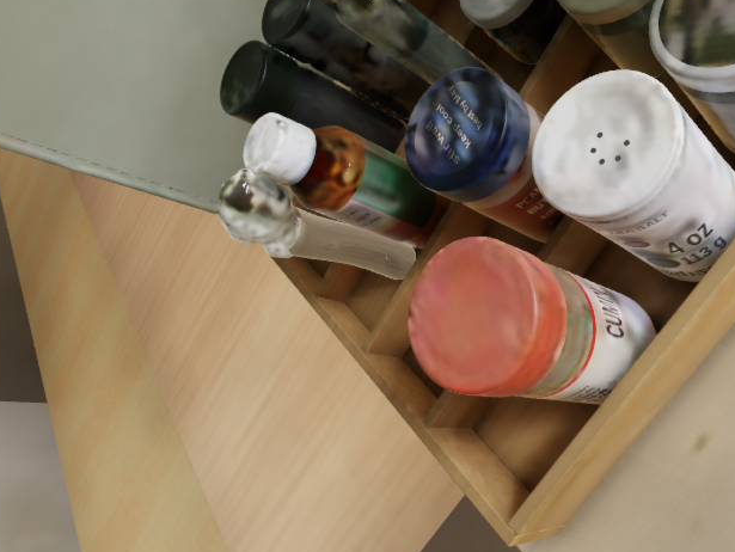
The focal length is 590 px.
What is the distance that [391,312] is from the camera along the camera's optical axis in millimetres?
344

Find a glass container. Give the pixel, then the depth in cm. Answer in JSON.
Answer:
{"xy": [259, 222], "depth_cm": 28.3}

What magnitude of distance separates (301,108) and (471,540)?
4.065ft

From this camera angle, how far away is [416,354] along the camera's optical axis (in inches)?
8.94

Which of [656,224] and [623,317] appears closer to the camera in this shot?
[656,224]

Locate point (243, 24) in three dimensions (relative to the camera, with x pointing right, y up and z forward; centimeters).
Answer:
(-9.4, 19.1, 44.8)

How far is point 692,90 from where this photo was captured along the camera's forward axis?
21.9 cm

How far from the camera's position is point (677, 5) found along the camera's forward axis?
21.2 cm

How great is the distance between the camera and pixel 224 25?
1.446ft

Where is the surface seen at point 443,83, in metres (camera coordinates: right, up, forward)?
(0.033, 0.084, 0.259)

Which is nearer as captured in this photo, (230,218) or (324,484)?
(230,218)

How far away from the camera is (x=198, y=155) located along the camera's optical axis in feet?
1.602

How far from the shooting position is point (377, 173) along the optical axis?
301 millimetres

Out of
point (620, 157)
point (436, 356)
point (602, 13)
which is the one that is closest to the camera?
point (620, 157)

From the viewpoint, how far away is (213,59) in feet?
1.477

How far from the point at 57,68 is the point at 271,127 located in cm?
21.8

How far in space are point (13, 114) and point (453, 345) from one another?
35.5 centimetres

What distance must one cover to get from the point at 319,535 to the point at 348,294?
1.439m
